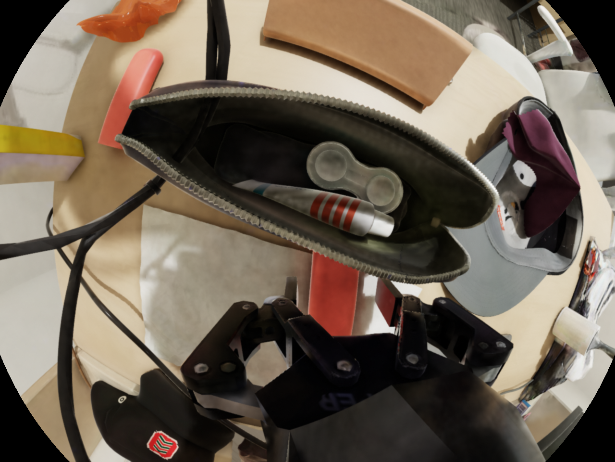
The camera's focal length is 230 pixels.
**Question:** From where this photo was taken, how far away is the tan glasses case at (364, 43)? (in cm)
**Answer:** 13.1 cm.

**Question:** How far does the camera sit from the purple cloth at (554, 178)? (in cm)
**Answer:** 12.6 cm.

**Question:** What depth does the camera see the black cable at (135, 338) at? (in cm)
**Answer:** 15.0 cm.

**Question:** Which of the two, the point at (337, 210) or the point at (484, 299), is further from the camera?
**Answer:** The point at (484, 299).

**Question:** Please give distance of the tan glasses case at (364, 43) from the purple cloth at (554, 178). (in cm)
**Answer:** 22.1 cm.

